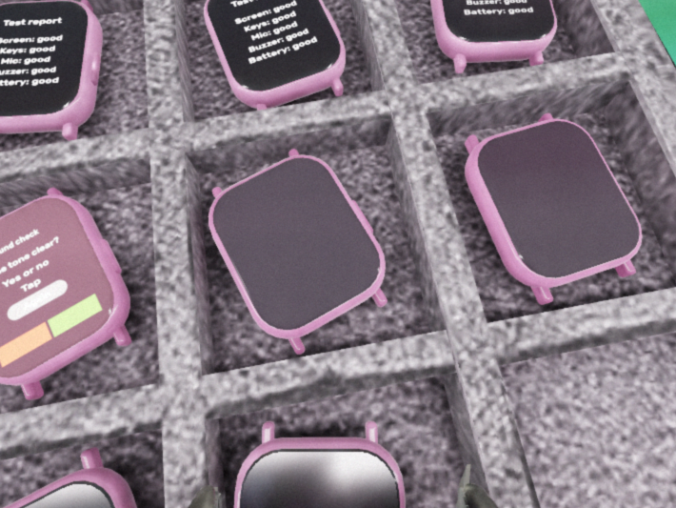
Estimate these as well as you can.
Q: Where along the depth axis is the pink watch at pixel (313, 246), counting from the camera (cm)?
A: around 11.8 cm
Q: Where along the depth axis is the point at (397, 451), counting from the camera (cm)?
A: around 12.0 cm
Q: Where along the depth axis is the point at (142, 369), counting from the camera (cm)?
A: around 12.4 cm
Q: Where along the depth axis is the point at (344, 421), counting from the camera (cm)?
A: around 12.1 cm
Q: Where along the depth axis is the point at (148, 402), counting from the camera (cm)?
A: around 10.8 cm
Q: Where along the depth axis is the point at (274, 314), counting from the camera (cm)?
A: around 11.3 cm
